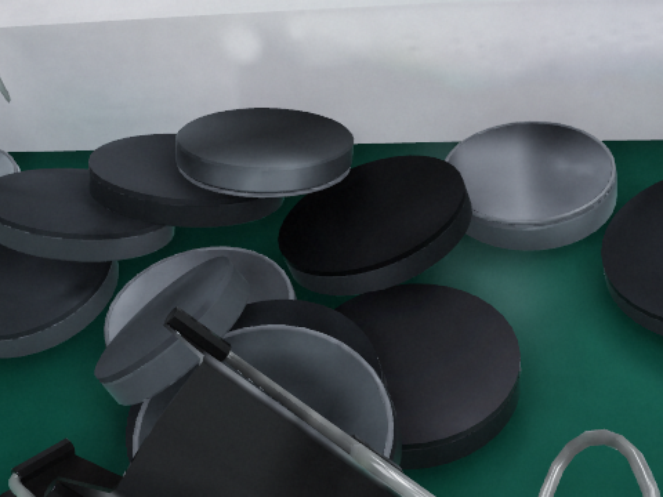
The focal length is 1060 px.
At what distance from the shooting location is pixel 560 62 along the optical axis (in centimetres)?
23.3

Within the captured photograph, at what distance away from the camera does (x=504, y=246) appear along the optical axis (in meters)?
0.221

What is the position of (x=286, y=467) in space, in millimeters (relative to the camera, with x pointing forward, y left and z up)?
(121, 5, -25)

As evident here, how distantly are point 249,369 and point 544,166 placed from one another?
0.374ft

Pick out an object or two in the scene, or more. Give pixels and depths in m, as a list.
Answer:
- disc (138,166): 0.234 m

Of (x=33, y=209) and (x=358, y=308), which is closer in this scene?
(x=358, y=308)

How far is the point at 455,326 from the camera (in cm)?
19.7

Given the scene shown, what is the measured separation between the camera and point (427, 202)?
21.4 cm

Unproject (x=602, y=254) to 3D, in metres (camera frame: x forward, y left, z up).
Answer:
(0.207, -0.053, -0.001)

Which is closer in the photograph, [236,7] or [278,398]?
[278,398]

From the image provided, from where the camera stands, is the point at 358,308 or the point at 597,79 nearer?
the point at 358,308

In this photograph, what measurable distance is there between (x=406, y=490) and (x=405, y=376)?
9.7cm

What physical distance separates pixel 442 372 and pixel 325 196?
58 mm

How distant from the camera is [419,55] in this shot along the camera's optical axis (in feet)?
0.781

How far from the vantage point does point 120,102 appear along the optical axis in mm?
259

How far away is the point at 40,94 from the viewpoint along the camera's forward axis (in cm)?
26.1

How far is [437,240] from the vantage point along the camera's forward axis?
0.205m

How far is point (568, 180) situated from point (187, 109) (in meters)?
0.093
